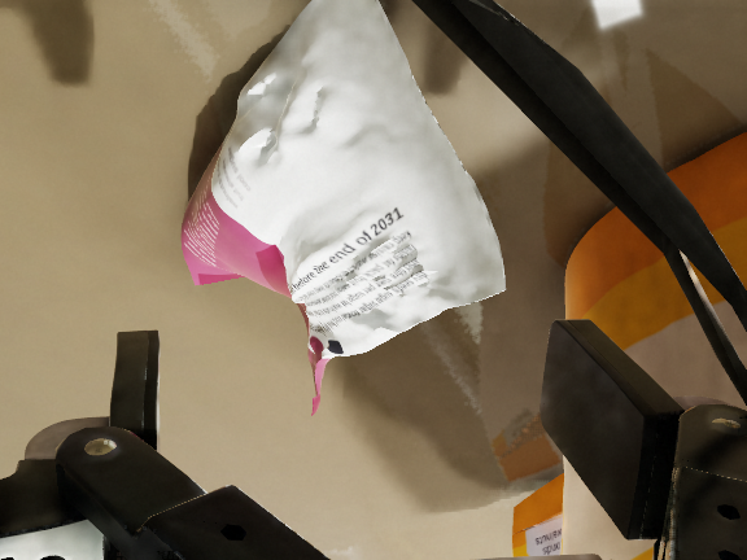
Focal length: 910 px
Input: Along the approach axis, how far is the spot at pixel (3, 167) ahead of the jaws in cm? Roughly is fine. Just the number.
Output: 7
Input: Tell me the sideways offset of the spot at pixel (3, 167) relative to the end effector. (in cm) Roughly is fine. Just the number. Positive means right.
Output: -7
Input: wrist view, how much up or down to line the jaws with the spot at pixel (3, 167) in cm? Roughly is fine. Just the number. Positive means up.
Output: 2
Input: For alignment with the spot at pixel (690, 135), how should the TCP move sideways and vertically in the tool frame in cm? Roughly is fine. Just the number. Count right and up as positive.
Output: (10, 3)
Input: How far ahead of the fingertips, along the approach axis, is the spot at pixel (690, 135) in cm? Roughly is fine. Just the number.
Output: 6
